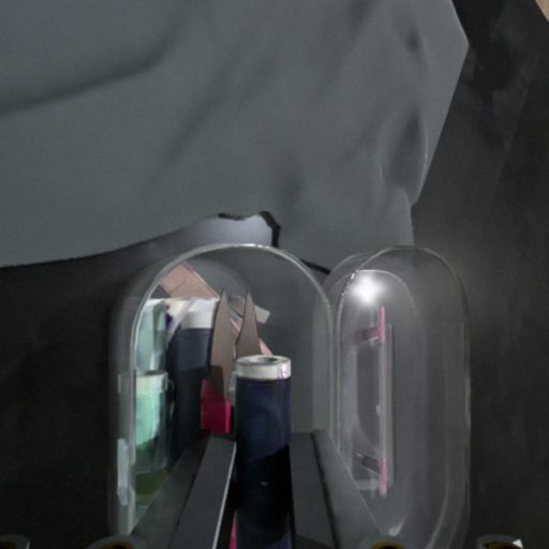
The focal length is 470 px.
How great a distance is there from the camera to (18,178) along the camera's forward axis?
0.504 feet

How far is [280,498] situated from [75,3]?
0.172 meters

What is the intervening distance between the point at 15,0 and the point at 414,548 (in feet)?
0.606

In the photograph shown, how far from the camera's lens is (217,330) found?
15.9cm

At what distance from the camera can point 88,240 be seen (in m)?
0.170

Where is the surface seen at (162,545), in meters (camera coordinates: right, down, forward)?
(-0.020, 0.048, 0.084)

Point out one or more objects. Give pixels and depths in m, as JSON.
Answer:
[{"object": "pink thread snips", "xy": [219, 402], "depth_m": 0.158}]

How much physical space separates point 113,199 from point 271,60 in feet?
0.287

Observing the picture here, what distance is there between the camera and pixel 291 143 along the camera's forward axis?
0.198 m

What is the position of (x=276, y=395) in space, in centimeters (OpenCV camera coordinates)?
(0.0, 3.3, 13.1)

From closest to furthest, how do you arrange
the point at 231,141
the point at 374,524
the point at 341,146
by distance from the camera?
the point at 374,524 → the point at 231,141 → the point at 341,146

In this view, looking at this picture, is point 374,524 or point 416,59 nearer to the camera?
point 374,524

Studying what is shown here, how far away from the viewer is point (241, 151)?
0.617 ft

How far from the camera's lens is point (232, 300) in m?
0.181

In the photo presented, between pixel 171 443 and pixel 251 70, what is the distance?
5.72 inches

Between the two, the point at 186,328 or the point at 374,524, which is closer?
the point at 374,524

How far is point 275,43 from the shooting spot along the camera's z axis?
198mm

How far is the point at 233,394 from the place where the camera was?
0.169 meters
